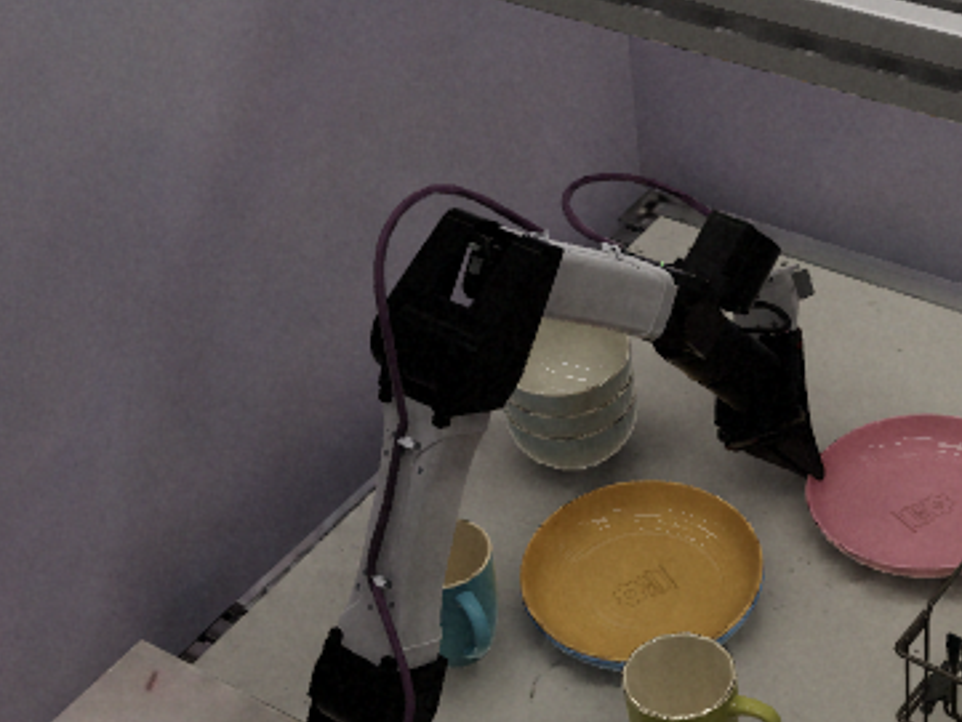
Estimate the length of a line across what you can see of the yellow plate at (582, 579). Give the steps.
Actual size: about 19.8 cm
Edges: (522, 598), (756, 538)
Apparent size = sqrt((756 - 522)^2 + (598 - 538)^2) = 242 px
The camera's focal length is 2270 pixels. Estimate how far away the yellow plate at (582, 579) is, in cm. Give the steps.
Distance = focal length * actual size / apparent size = 2270 * 19.8 / 242 = 185.7 cm
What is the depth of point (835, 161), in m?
2.165
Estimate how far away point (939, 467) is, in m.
1.941
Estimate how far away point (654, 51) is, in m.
2.228
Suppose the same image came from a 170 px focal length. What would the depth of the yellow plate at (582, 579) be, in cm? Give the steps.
Distance = focal length * actual size / apparent size = 170 * 19.8 / 242 = 13.9 cm
